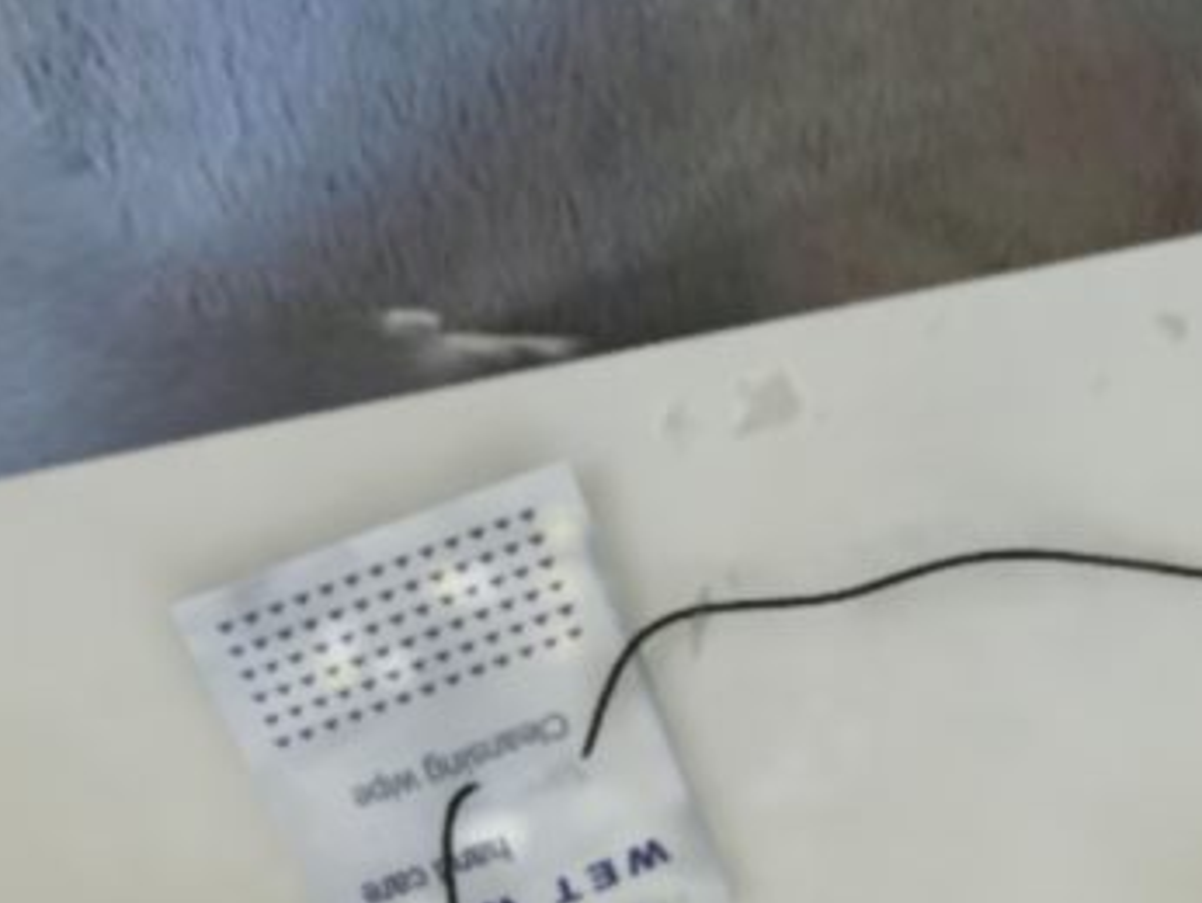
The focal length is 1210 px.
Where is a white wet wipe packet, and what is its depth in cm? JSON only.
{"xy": [349, 699], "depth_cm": 19.4}
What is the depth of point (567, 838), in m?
0.200
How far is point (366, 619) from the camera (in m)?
0.191
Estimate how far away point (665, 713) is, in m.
0.200
